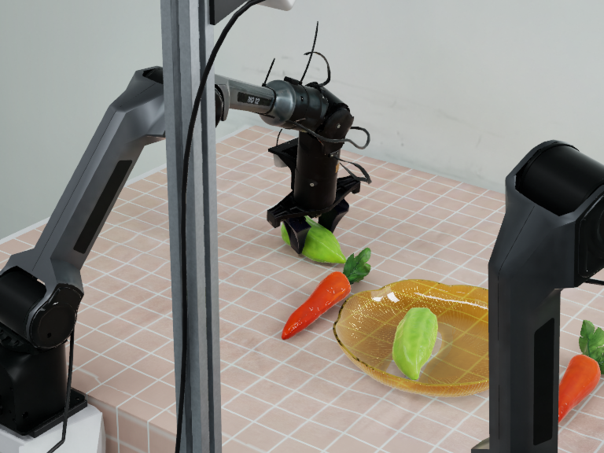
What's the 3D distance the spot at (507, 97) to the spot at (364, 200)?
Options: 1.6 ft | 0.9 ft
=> 0.9 ft
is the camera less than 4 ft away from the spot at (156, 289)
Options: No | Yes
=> No
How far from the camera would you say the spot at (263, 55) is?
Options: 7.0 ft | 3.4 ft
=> 7.0 ft
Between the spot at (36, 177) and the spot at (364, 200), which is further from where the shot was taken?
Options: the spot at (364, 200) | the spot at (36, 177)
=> the spot at (36, 177)
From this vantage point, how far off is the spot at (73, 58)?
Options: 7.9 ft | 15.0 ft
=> 7.9 ft
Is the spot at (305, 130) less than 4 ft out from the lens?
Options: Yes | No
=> No
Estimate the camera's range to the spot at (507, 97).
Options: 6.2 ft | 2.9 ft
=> 6.2 ft
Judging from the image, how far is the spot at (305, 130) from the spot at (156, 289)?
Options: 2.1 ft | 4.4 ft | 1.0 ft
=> 1.0 ft
